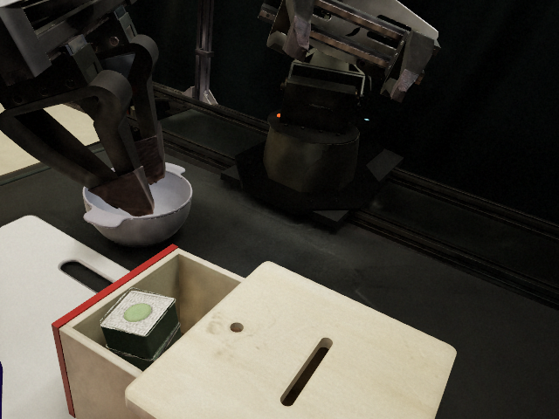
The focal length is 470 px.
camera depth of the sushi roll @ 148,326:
12 in
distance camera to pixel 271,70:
33 in
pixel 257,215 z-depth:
25 in
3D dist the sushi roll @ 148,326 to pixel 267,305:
3 in
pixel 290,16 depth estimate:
13 in
